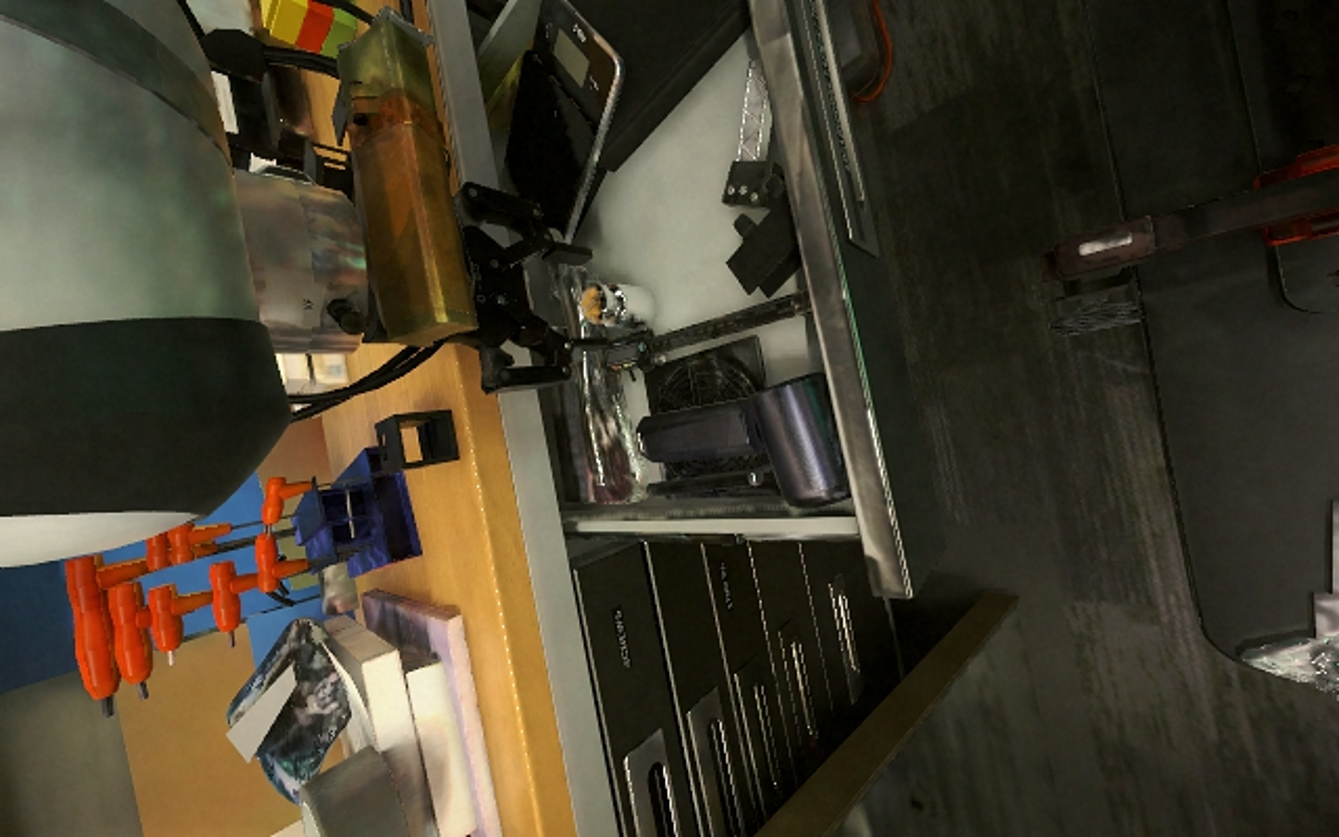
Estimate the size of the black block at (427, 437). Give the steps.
True size ≈ 6.8 cm
Edge pixels: (379, 446), (456, 433)
Apparent size = √((456 − 379)² + (446 − 433)²) = 78 px
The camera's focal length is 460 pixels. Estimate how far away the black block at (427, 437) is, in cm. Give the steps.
Depth = focal length × true size / apparent size = 460 × 6.8 / 78 = 40.1 cm
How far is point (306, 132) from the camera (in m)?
0.564
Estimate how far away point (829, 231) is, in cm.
23.9
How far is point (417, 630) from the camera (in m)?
0.465
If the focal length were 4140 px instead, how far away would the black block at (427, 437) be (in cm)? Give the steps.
Depth = focal length × true size / apparent size = 4140 × 6.8 / 78 = 360.9 cm
